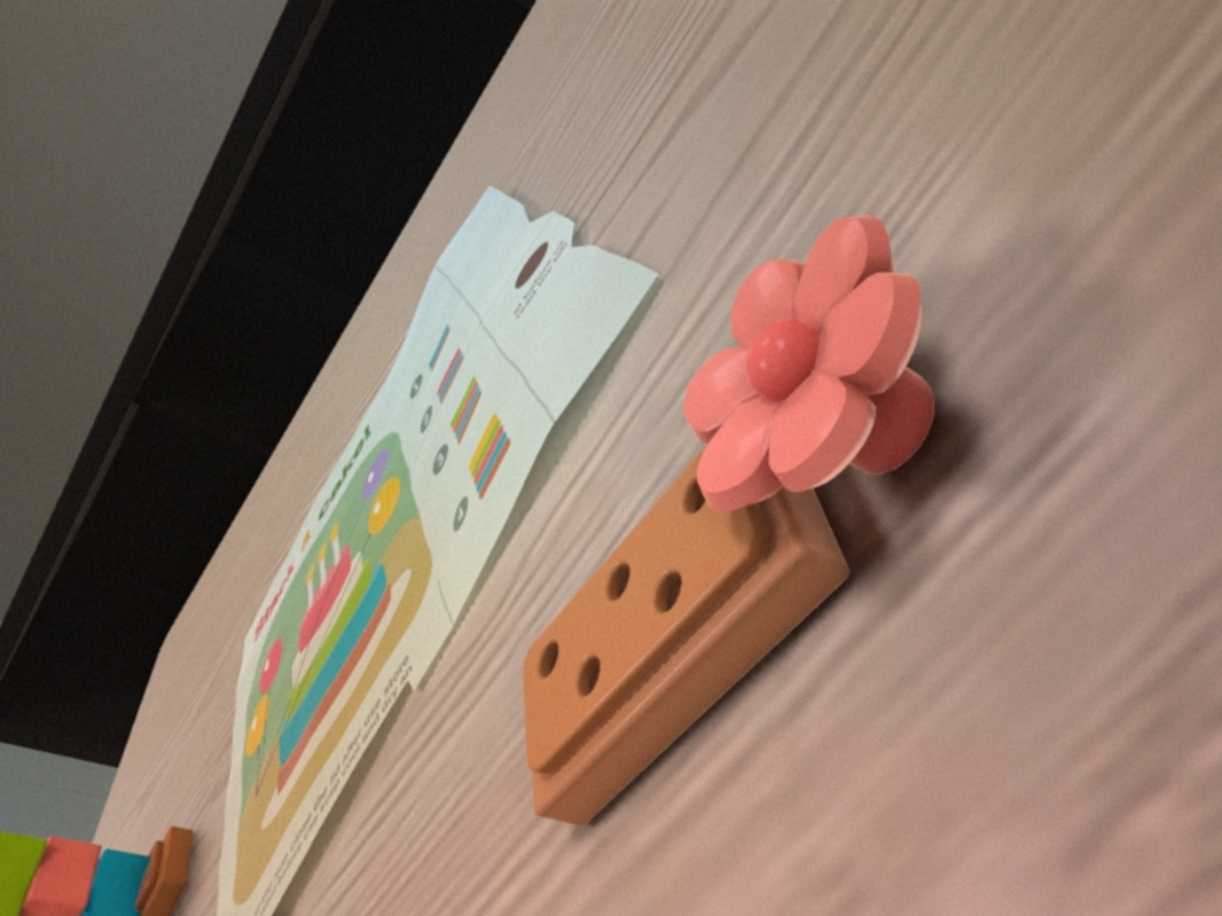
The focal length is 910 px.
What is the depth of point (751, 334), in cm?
12.3
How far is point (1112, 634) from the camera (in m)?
0.087
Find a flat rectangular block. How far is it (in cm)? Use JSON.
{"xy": [681, 564], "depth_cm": 12.9}
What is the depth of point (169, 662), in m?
0.673
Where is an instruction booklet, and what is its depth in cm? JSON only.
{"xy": [354, 649], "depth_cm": 27.6}
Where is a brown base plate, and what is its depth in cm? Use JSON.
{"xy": [158, 902], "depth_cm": 34.4}
